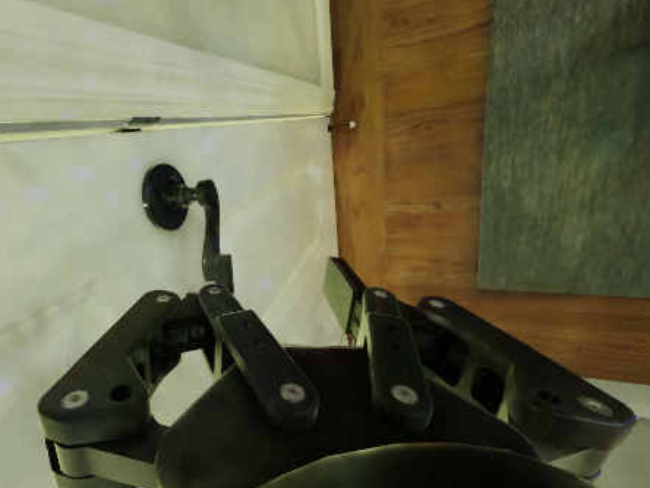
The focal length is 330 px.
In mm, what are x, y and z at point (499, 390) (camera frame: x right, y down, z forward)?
(48, 47, 122)

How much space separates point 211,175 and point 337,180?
0.828 meters

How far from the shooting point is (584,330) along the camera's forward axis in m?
1.238

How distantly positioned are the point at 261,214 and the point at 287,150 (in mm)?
196

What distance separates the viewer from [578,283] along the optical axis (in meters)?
1.188

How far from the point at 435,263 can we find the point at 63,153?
116.3cm

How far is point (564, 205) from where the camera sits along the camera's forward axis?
1124 millimetres

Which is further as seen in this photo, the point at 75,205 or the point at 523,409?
the point at 75,205

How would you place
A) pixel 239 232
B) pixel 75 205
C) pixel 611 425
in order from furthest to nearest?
pixel 239 232, pixel 75 205, pixel 611 425

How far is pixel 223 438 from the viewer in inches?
2.49

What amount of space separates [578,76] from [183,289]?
1090 mm

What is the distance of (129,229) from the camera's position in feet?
0.800

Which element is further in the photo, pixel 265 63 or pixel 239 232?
pixel 265 63

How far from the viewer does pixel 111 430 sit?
59 millimetres

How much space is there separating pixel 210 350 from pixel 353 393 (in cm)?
5.8

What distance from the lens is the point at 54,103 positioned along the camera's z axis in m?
0.174

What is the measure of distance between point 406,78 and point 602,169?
53.7 centimetres

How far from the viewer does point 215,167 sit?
0.392 metres

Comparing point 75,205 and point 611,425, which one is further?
point 75,205

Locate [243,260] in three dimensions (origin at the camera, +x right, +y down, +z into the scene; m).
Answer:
(-0.136, 0.025, 0.468)

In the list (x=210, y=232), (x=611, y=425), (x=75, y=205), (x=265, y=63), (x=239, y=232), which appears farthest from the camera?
(x=265, y=63)

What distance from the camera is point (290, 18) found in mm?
696

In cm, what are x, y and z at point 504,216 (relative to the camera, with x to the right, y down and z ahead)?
(45.3, -7.2, 115.2)
